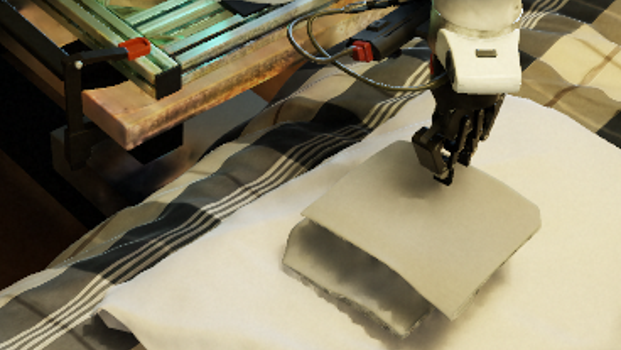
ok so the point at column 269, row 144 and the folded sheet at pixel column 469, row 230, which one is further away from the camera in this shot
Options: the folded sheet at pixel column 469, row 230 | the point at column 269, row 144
the point at column 269, row 144
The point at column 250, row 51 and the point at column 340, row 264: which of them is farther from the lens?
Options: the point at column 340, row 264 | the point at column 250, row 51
the point at column 250, row 51
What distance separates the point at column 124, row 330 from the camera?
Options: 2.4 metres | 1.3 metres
1.3 metres
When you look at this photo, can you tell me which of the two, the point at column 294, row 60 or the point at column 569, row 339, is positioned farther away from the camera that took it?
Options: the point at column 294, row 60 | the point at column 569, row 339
the point at column 294, row 60
